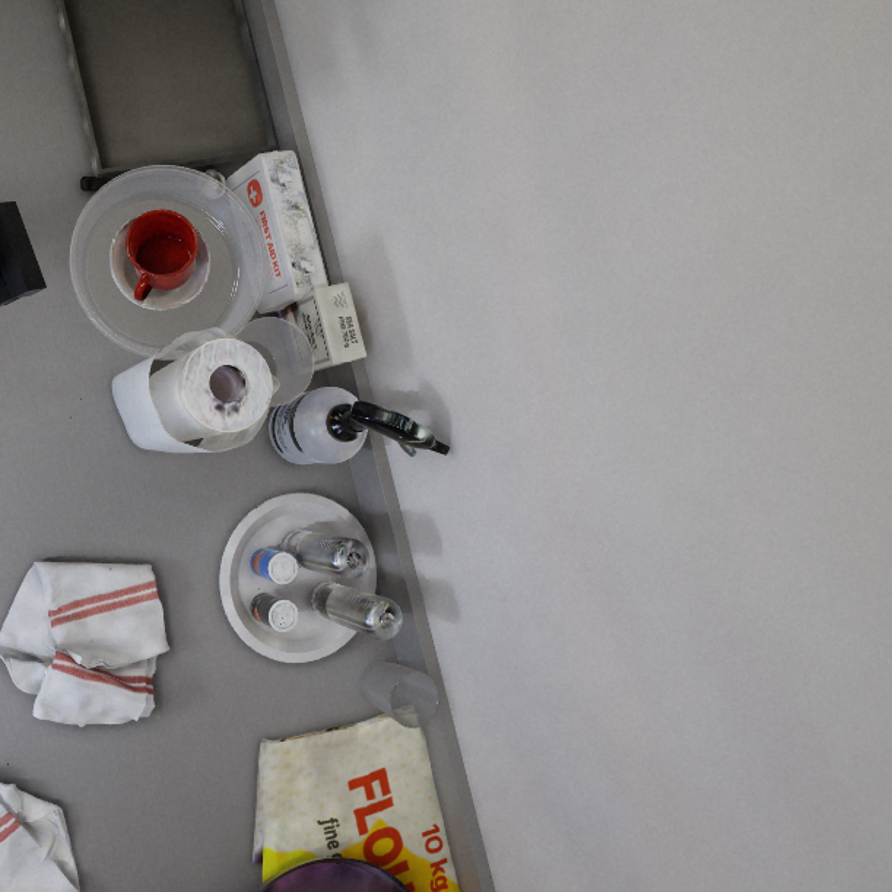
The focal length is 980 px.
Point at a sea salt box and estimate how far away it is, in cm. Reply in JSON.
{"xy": [320, 310], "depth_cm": 125.0}
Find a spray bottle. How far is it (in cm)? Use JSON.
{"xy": [335, 410], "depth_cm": 122.8}
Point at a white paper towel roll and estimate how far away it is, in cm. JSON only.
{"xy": [194, 402], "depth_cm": 107.0}
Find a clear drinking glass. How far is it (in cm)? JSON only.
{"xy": [408, 685], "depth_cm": 136.7}
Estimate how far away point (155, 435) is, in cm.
112.8
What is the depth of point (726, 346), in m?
0.718
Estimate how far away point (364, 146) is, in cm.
120.0
